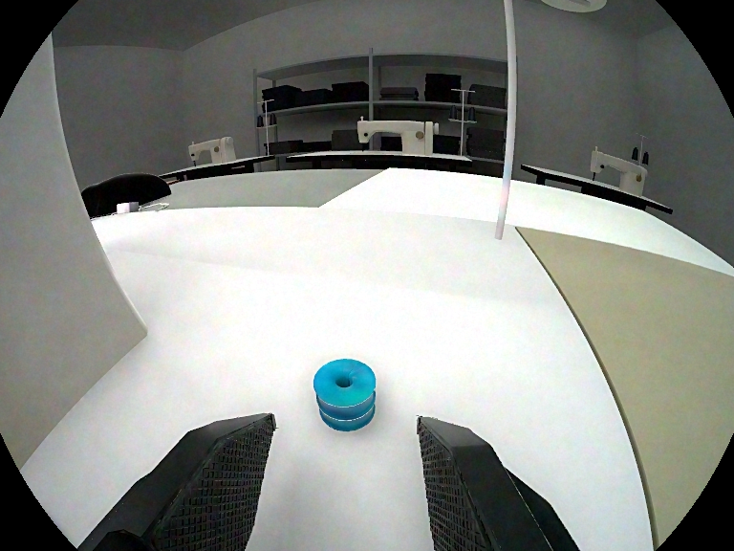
Of the pair point 371,404 and point 296,190, the one farther out is point 296,190.
The camera is separated from the blue bobbin at 346,400 by 7.8 cm.
For point 369,176 versus point 63,282, the deeper object is point 369,176.
The real-world distance between point 652,292 and the blue bobbin at 346,400 is approximately 28.1 cm.
The nearer to the camera, of point 409,126 and point 69,258, is point 69,258.
